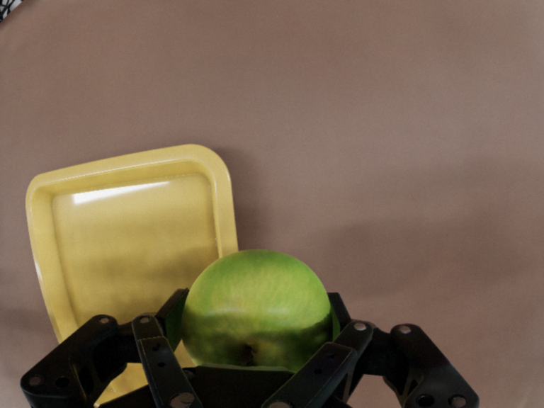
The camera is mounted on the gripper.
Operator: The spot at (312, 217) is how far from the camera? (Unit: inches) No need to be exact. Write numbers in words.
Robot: ten inches
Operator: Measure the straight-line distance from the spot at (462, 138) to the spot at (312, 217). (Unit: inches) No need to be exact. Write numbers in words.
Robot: eight inches
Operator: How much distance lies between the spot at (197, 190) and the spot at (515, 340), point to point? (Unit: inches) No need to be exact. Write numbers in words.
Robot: twenty inches
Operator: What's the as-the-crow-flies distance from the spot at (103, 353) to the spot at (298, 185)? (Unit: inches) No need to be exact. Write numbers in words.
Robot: eight inches
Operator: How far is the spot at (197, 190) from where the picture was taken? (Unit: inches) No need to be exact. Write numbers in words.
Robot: ten inches
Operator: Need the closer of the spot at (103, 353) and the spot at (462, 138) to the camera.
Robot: the spot at (103, 353)
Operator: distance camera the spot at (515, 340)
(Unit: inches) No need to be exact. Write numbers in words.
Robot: ten inches
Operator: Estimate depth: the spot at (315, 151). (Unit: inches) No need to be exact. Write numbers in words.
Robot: ten inches
